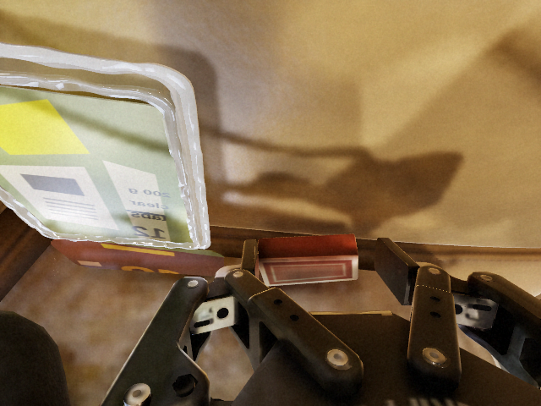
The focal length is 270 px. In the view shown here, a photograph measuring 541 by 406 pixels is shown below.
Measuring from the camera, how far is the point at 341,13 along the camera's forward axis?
62 mm

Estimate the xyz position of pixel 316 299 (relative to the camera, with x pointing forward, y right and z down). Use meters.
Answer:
(0.180, 0.031, 0.065)

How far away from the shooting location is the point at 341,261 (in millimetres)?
152

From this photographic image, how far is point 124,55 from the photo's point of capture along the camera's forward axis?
76 mm

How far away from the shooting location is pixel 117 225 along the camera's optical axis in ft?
0.417

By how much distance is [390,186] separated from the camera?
0.401 feet

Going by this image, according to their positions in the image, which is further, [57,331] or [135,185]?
[57,331]

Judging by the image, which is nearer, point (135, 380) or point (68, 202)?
point (135, 380)

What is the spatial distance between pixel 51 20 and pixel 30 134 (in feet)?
0.109

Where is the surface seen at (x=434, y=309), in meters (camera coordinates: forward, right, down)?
(0.086, 0.053, 0.035)

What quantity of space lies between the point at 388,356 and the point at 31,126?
4.91 inches

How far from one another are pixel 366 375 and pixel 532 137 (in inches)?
3.76

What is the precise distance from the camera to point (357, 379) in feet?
0.210

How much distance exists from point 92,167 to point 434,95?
0.371 ft

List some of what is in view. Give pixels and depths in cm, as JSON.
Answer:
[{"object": "green blister pack", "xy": [65, 180], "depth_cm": 10.0}]

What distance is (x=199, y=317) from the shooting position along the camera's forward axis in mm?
107

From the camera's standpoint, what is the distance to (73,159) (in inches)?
3.55

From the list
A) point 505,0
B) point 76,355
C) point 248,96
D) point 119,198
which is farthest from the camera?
point 76,355
